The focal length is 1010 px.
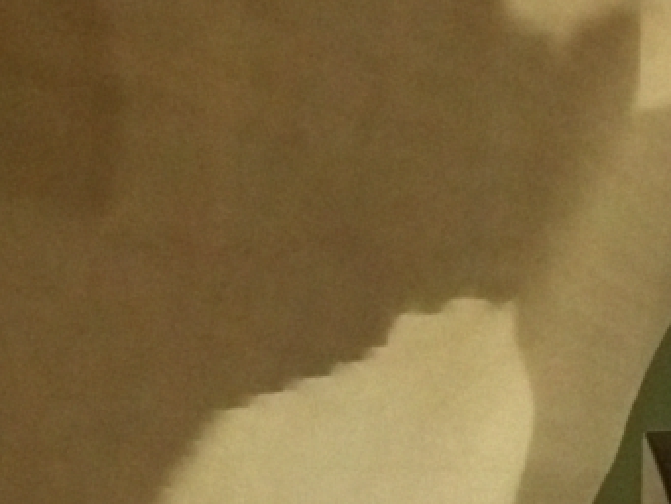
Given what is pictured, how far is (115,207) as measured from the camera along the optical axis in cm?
15.4

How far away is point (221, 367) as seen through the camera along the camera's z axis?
0.575ft

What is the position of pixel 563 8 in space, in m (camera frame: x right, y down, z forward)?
(0.050, -0.052, 0.216)

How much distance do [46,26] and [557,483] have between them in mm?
190

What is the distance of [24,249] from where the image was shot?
14.6 centimetres

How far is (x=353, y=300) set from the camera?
194 mm

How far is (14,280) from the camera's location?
0.146 m

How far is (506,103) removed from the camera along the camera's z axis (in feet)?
0.693

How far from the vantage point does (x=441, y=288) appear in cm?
21.2

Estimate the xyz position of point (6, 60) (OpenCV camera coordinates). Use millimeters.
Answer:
(-40, -23, 138)

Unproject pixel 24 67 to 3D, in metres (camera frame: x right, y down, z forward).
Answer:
(-0.038, -0.023, 0.139)

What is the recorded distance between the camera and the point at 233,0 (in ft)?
0.519

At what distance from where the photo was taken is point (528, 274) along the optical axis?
234mm
